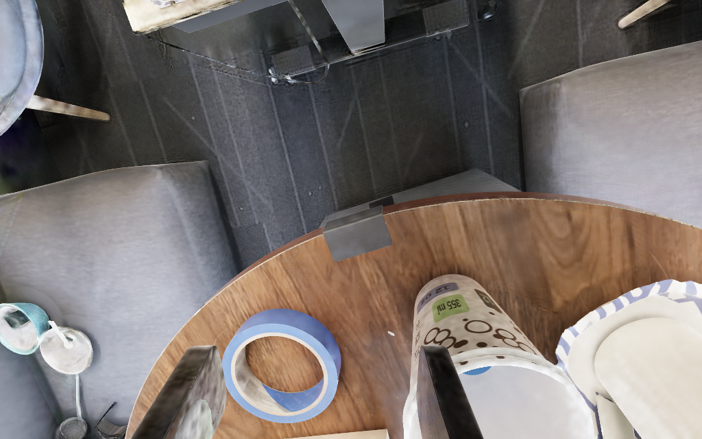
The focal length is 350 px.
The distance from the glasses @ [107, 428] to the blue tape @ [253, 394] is 50 in.
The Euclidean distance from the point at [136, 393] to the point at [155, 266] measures 18 in.
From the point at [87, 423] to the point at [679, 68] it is 81 in.
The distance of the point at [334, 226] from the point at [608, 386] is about 9 in.
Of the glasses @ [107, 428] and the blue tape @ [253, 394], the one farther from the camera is the glasses.
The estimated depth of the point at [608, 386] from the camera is 10 in.
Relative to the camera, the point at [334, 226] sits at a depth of 11 in.
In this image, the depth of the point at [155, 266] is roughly 41 in.
